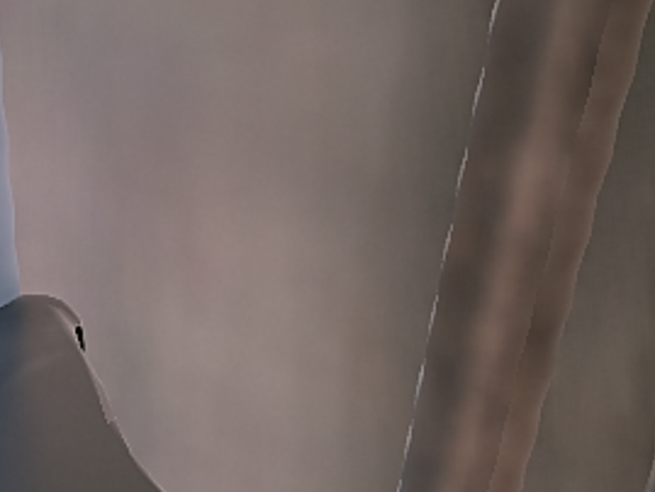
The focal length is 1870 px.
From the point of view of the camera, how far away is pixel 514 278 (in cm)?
11.0

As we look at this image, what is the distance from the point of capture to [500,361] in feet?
0.38

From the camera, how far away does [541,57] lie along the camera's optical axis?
99mm

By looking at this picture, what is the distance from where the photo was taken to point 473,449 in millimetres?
121

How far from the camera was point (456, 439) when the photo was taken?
12.0cm

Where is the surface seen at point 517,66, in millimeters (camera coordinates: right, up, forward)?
(10, 10, 101)

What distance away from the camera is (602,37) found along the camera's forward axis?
9.8 cm

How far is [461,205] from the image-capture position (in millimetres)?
110

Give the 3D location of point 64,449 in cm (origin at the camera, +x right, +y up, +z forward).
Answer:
(-1.3, -1.0, 9.5)

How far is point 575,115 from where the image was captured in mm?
101

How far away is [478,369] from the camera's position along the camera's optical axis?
0.12m
